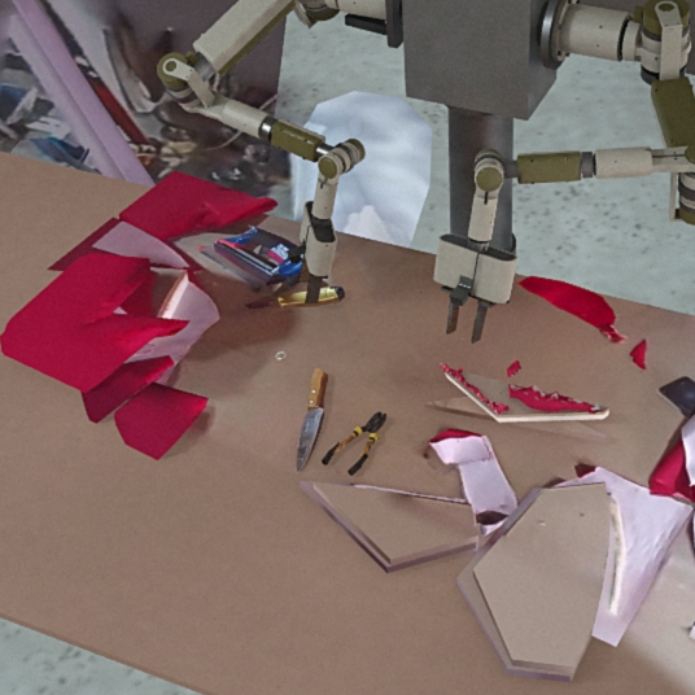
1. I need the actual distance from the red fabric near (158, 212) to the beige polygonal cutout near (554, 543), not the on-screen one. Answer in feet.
4.3 ft
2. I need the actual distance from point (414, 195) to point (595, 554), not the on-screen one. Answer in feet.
8.2 ft
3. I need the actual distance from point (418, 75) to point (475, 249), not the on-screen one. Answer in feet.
1.8 ft
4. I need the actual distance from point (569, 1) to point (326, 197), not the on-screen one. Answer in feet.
2.0 ft
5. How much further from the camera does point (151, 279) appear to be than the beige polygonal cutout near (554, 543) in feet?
2.1 ft
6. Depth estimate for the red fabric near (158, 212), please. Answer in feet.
11.7 ft
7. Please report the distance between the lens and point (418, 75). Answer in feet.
10.6 ft
